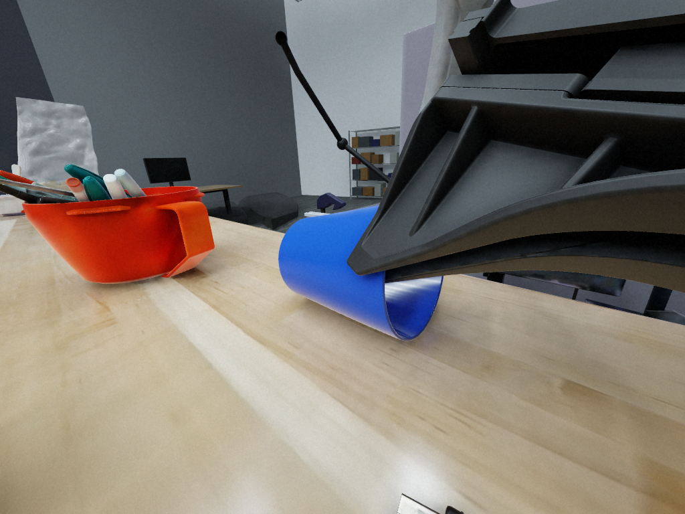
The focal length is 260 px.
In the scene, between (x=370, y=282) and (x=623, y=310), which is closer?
(x=370, y=282)

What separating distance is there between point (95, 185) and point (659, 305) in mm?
597

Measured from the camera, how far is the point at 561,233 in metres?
0.088

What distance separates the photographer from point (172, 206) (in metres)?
0.224

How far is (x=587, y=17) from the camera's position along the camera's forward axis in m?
0.064

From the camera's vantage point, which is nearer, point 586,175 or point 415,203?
point 586,175

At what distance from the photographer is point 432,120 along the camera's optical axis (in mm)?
106

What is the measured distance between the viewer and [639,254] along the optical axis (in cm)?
7.4

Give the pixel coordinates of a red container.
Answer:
(161, 233)

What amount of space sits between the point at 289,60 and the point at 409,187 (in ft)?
2.814

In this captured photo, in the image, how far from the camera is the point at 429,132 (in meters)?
0.108

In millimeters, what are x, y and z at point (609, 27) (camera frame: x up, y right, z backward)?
(54, 62, -61)

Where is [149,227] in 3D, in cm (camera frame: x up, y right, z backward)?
(2.6, -17.4, -23.3)

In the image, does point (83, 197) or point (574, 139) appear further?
point (83, 197)

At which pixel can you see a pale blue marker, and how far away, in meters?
[134, 193], 0.220 meters

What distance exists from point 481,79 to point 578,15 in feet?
0.083

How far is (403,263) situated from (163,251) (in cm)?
24.7

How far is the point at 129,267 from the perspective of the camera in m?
0.240

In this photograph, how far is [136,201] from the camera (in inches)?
8.69
